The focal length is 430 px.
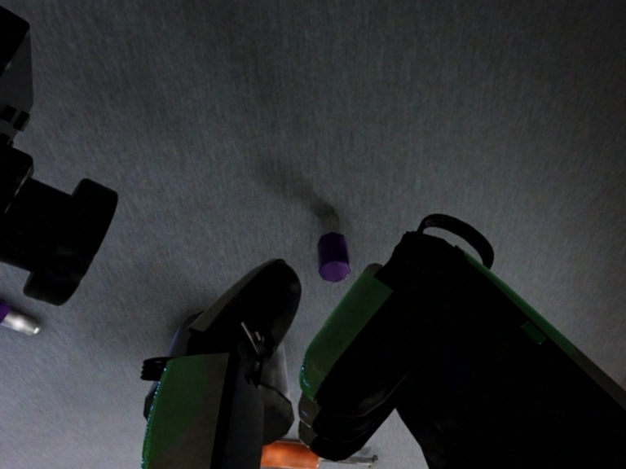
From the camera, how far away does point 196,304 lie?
0.29 meters

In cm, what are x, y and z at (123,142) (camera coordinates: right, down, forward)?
(-9.5, -4.7, 21.7)

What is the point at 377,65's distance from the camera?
19.5cm

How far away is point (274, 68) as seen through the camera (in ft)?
0.64

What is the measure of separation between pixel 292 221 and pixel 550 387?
0.18 meters

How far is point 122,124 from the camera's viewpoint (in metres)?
0.21

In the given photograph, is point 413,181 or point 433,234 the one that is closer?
point 413,181

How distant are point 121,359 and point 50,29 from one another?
0.24 meters

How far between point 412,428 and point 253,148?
0.15 metres

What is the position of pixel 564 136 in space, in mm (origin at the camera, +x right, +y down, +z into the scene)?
(128, -50, 218)

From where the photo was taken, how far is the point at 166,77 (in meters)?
0.20

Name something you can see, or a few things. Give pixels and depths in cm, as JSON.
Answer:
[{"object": "small purple-capped cylinder", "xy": [336, 262], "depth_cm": 20.8}]

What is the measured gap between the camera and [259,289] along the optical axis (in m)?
0.17

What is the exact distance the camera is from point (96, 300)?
29.0 cm

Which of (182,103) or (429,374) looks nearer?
(429,374)

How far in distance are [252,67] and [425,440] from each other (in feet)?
0.54

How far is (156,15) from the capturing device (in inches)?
7.09

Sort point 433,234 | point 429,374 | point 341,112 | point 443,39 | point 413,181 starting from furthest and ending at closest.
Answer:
1. point 433,234
2. point 413,181
3. point 341,112
4. point 443,39
5. point 429,374
